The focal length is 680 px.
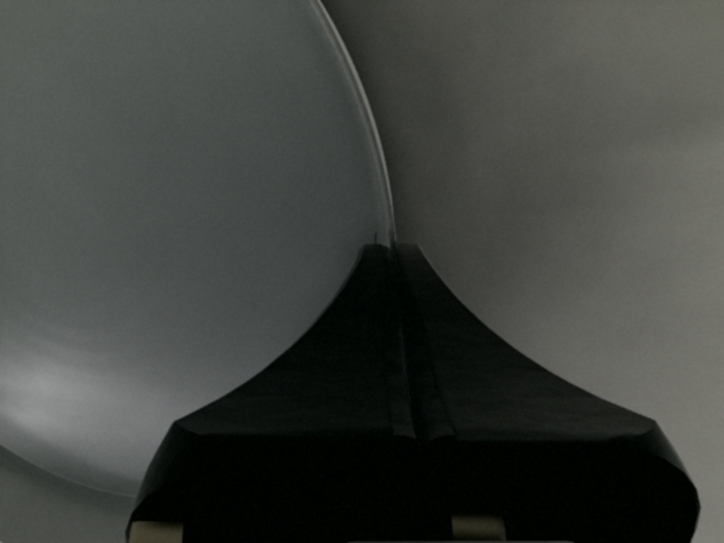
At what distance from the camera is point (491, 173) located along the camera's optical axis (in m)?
0.152

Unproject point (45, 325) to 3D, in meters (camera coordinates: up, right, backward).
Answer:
(-0.014, -0.083, -0.179)

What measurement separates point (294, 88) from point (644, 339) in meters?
0.096

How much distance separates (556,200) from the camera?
15.0 centimetres

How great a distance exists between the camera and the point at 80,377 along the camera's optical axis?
18.2 cm

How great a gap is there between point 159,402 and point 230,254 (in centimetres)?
5.0

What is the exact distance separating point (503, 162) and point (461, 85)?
0.063 ft

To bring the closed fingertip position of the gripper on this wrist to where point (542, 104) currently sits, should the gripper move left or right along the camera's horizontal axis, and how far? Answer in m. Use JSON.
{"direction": "right", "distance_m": 0.033}

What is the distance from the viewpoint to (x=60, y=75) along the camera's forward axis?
0.150m

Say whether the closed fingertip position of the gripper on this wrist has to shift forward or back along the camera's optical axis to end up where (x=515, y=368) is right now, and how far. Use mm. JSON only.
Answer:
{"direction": "back", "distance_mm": 49}

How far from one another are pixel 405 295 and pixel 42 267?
114mm

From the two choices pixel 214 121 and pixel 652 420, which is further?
pixel 214 121

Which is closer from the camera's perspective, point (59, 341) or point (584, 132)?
point (584, 132)

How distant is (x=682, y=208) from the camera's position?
14.3 cm

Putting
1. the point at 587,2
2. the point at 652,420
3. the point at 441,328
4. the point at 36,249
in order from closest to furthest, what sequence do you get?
the point at 652,420
the point at 441,328
the point at 587,2
the point at 36,249

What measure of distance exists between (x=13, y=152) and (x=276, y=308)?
2.91 inches

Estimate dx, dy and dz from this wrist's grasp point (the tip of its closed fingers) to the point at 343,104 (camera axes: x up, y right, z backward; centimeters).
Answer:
(3.8, -0.9, -0.5)

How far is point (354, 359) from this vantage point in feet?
0.263

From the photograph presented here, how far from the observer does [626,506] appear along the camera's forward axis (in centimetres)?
5.9

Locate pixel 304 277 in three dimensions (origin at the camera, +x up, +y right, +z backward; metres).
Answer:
(-0.001, -0.012, -0.149)

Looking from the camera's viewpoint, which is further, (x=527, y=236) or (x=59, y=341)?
(x=59, y=341)

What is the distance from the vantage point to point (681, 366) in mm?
155

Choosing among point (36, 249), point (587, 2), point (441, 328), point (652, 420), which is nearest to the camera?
point (652, 420)

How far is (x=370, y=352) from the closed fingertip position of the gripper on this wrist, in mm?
45

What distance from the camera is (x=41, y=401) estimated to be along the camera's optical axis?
7.49 inches

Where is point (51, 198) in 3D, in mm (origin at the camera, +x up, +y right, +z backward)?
(18, -75, -163)
